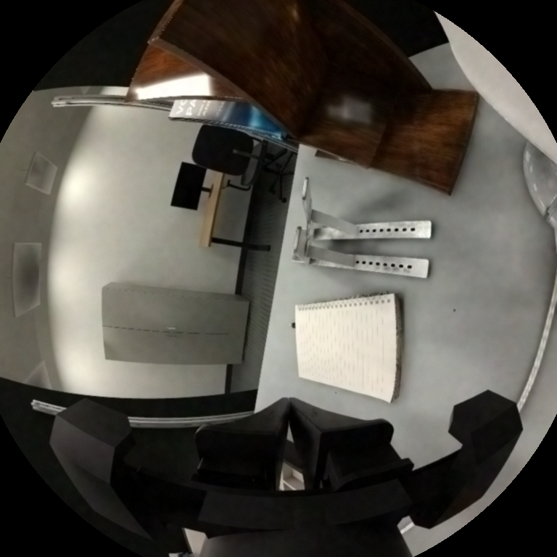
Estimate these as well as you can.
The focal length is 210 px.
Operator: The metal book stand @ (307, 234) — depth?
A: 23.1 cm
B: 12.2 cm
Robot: A
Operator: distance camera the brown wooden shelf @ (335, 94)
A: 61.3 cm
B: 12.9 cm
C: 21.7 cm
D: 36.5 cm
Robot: C
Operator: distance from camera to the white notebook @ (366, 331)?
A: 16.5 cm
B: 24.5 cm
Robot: B
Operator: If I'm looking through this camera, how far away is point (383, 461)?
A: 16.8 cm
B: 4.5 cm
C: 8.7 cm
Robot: B
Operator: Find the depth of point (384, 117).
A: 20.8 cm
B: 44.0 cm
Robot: A
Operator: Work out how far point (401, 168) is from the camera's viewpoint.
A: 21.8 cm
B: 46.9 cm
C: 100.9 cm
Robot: A
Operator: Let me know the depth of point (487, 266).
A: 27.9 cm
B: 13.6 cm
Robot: B
